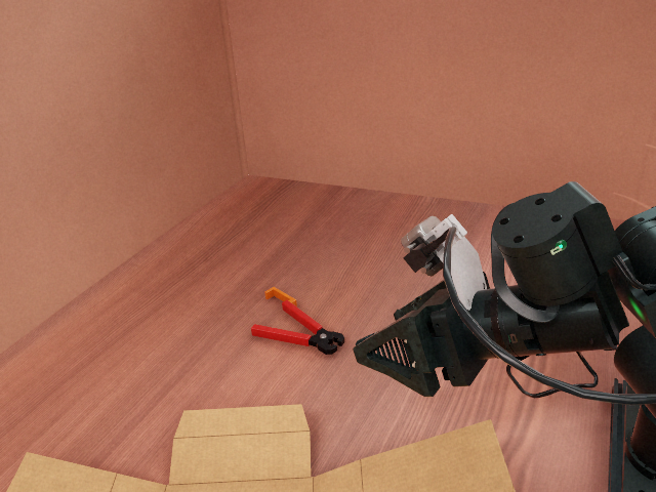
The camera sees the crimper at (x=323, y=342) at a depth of 78.4 centimeters.
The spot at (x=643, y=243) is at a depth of 44.8 centimeters.
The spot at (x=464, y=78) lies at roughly 102.8 centimeters from the camera.
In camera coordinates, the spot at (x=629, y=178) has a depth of 100.7 centimeters.
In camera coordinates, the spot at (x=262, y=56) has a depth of 115.1 centimeters.
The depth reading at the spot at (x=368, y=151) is 116.5 centimeters.
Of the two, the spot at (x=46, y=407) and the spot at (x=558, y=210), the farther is the spot at (x=46, y=407).
